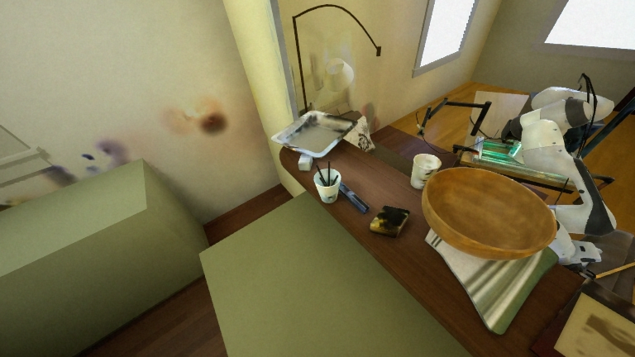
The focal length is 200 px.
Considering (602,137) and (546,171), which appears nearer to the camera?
(546,171)

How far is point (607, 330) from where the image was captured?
41.8cm

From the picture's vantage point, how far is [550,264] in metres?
0.522

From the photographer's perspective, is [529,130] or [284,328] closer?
[284,328]

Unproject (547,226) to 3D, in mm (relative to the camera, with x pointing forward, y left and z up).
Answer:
(476, -545, -115)

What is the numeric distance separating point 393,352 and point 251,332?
0.413 metres

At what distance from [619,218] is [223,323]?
2.994m

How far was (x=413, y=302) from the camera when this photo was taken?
24.61 inches

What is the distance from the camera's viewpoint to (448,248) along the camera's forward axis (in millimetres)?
572

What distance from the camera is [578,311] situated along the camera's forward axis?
445 millimetres

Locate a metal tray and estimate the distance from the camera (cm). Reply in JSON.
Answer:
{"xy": [323, 135], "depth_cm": 108.7}

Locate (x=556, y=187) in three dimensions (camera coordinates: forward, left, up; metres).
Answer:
(1.153, -1.373, -0.050)

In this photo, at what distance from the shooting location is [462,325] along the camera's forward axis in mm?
454

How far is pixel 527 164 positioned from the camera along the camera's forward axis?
30.65 inches

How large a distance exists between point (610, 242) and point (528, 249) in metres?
0.998

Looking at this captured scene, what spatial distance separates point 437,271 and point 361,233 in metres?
0.222

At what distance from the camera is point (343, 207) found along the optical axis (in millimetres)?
726

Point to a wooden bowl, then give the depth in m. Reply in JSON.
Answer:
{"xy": [455, 200], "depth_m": 0.654}

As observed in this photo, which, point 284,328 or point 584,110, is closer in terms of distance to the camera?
point 284,328
